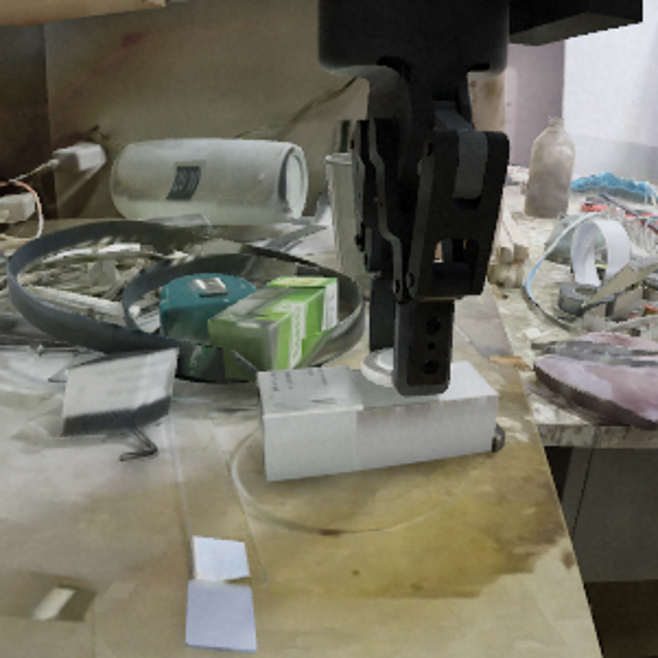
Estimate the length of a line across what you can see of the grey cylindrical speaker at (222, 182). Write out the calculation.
Actual size ~ 21.5 cm
Edge pixels: (109, 182), (308, 182)
Apparent size = 308 - 109 = 199 px
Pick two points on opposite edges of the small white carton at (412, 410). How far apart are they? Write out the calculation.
Actual size ~ 10.2 cm
Edge pixels: (260, 427), (498, 401)
Apparent size = sqrt((498 - 260)**2 + (427 - 401)**2) = 239 px
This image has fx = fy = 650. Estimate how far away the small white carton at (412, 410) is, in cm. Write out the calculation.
Distance from the camera = focal length * actual size / apparent size = 650 * 10.2 / 239 = 27.7 cm
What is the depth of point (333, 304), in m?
0.39
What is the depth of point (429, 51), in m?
0.20
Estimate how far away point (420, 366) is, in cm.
24.1
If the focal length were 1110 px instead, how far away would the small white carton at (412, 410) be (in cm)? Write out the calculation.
Distance from the camera = focal length * actual size / apparent size = 1110 * 10.2 / 239 = 47.4 cm
